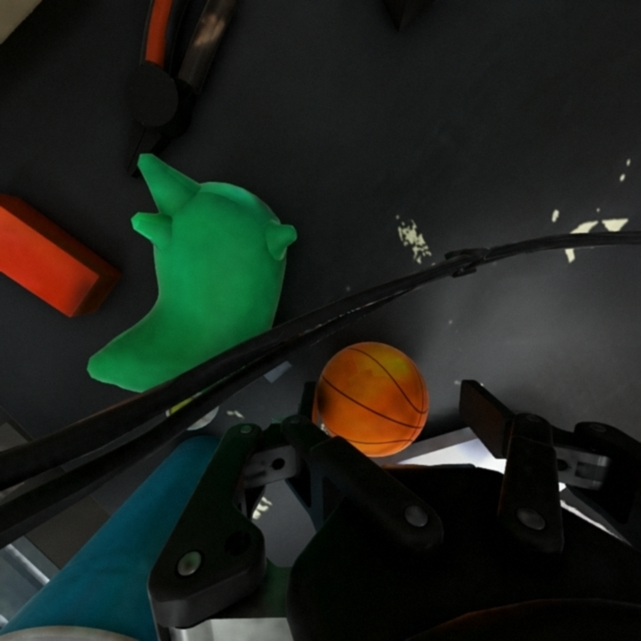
Measured from the camera, the closer of the orange block at (37, 249) and the orange toy basketball at (381, 391) is the orange toy basketball.
The photo places the pliers at (152, 101) at a depth of 15 centimeters.
Judging by eye, the green toy at (189, 325) is 13 centimeters from the camera.
Judging by eye, the point at (32, 578) is 20 centimeters from the camera.
A string stretched from the orange block at (37, 249) to the pliers at (152, 101) would measure 10 centimeters.
The orange toy basketball at (381, 391) lies at a distance from the green toy at (189, 325) of about 9 centimeters.
Measured from the camera, the point at (639, 260) is 18 centimeters away.
Between the point at (586, 355) and the point at (212, 522), the one lying at greater depth is the point at (586, 355).
